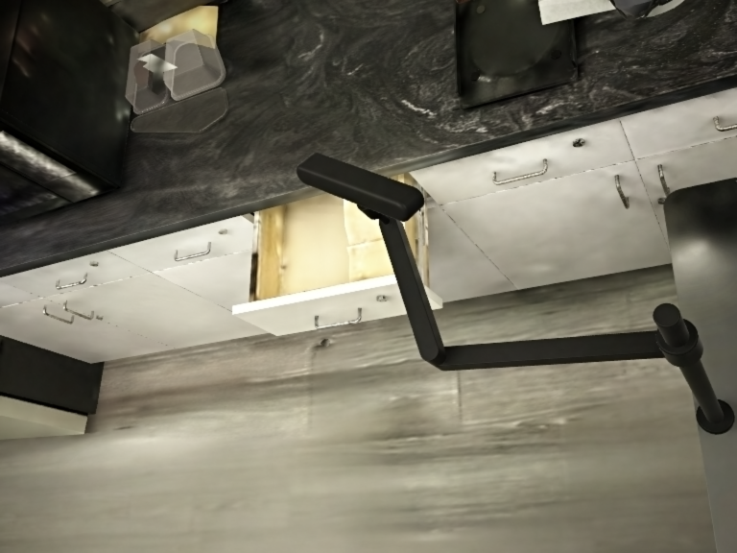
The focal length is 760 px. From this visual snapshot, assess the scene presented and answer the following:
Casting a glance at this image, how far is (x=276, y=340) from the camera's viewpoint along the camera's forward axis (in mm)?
2502

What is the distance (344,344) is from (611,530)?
3.101ft

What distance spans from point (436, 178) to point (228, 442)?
4.415 feet

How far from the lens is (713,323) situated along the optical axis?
1.18 metres

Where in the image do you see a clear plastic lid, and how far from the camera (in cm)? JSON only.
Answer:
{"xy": [179, 116], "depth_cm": 176.2}

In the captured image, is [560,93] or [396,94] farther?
[396,94]

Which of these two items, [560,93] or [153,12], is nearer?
[560,93]

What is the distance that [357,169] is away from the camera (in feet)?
2.93

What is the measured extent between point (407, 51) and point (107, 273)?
97.1 cm

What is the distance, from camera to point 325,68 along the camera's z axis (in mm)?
1592

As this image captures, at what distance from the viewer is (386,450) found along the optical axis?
7.159 ft

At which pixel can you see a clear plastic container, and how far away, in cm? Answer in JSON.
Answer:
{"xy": [147, 82], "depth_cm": 177.6}

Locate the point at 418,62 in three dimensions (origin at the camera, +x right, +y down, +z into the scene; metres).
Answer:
(0.098, -0.417, 1.477)

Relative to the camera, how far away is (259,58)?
5.585ft

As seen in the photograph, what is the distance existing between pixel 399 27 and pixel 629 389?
1.07m

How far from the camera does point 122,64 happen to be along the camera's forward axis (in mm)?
1857

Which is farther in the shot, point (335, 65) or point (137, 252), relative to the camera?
point (137, 252)

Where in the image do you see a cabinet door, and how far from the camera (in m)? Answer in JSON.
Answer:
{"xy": [523, 233], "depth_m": 1.723}

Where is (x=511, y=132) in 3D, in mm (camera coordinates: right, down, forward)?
(249, -251, 1324)

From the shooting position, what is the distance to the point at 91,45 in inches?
69.80
